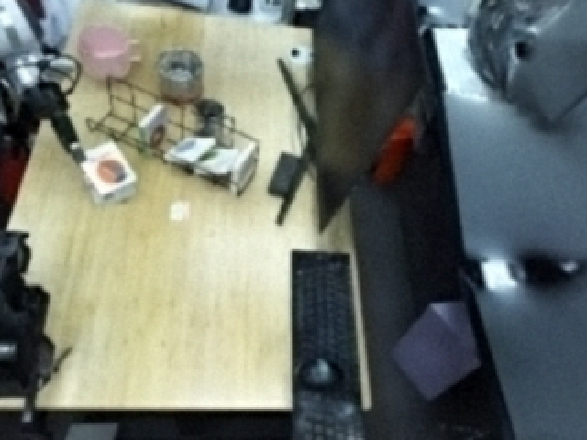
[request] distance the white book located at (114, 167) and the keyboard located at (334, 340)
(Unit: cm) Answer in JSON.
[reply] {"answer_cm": 62}
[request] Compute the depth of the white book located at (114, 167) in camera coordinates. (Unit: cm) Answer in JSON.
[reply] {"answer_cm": 114}
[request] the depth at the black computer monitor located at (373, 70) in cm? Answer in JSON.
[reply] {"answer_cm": 101}
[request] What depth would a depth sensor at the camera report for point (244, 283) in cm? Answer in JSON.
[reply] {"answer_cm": 108}
